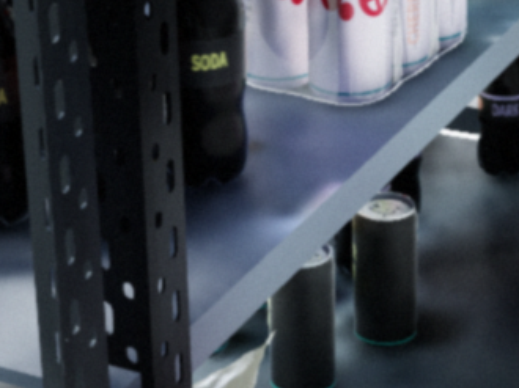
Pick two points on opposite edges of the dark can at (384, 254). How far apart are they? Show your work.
Real span ≈ 14.3 cm
Endpoints: (384, 191), (384, 348)
Span in pixels = 348 − 191 = 157 px
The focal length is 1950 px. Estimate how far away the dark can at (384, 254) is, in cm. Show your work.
Distance from the camera = focal length × real span / span in pixels = 1950 × 14.3 / 157 = 177.6 cm
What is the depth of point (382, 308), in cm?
175.8
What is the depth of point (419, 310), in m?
1.844
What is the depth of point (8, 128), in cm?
116.0
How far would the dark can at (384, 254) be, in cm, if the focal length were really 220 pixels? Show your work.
Distance from the camera = focal length × real span / span in pixels = 220 × 14.3 / 157 = 20.0 cm
